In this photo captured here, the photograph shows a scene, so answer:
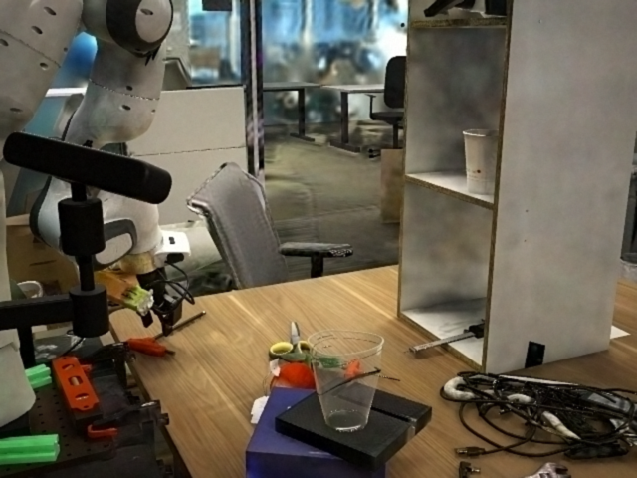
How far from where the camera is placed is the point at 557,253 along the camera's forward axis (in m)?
1.241

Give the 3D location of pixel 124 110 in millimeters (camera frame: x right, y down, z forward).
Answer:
(-294, -196, 1059)

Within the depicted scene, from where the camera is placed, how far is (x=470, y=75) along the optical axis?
142.4cm

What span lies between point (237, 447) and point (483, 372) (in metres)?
0.473

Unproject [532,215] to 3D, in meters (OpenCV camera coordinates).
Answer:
(0.368, -0.040, 1.195)

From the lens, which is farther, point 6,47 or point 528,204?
point 528,204

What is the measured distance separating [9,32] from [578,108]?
88.0 cm

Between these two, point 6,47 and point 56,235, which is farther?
point 56,235

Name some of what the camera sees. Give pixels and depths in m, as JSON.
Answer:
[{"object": "digital caliper", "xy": [472, 331], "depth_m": 1.380}, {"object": "black rectangular slab", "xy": [374, 449], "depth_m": 0.846}, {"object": "clear cup", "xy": [335, 381], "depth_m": 0.866}, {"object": "orange spirit level", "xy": [71, 377], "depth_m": 1.092}]

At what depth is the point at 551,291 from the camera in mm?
1259

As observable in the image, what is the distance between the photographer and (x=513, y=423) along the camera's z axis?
43.22 inches

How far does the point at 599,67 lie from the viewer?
46.16 inches

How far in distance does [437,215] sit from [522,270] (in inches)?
11.87

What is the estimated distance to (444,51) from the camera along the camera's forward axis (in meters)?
1.386

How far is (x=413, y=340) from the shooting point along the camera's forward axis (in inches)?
55.17

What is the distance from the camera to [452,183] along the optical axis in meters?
1.334

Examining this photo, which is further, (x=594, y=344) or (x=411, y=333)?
(x=411, y=333)

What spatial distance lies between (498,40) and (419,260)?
482 millimetres
